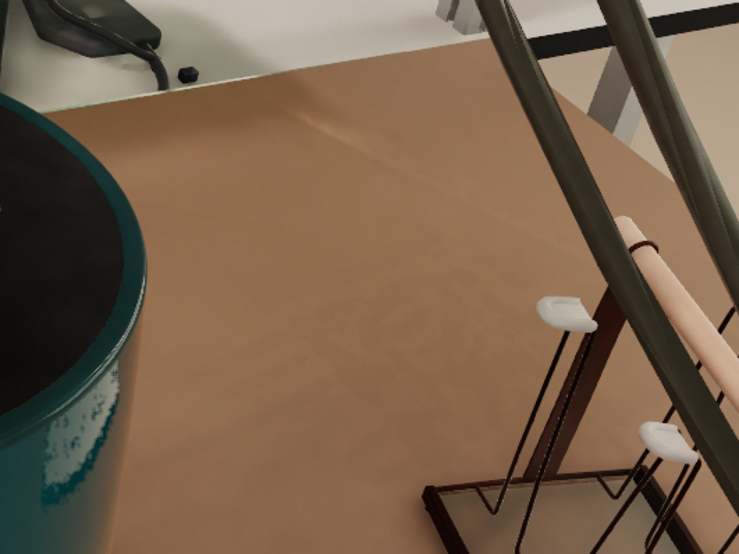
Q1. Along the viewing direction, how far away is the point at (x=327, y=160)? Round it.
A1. It's 1.03 m away.

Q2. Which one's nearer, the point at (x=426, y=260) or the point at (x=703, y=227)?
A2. The point at (x=703, y=227) is nearer the lens.

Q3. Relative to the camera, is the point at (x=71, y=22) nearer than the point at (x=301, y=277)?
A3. nope

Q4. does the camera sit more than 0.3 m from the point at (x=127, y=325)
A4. yep

